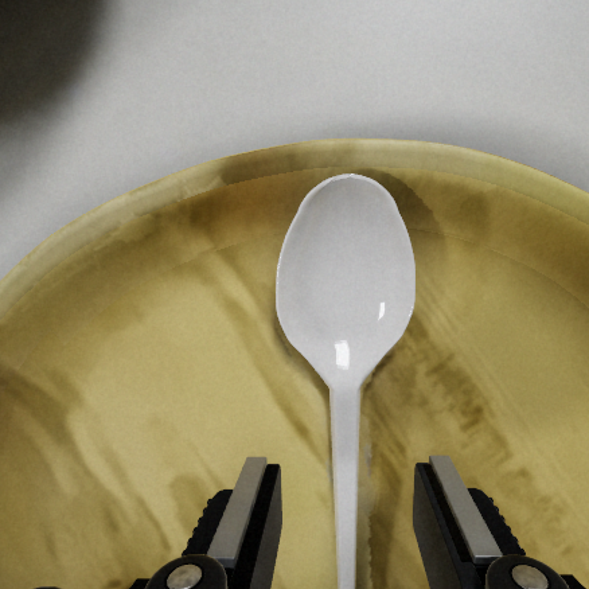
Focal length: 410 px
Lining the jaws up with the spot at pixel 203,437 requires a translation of 4.5 centimetres to the left and 0.2 centimetres up.
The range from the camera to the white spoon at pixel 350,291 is 11.8 centimetres.
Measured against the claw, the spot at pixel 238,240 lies left.
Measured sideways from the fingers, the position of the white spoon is 0.1 centimetres to the right.
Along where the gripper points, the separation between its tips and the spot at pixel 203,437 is 2.3 centimetres.
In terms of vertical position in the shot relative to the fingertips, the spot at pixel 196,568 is further down.
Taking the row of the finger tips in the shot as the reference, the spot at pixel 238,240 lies above it.
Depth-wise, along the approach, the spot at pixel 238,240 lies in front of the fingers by 1.9 centimetres.
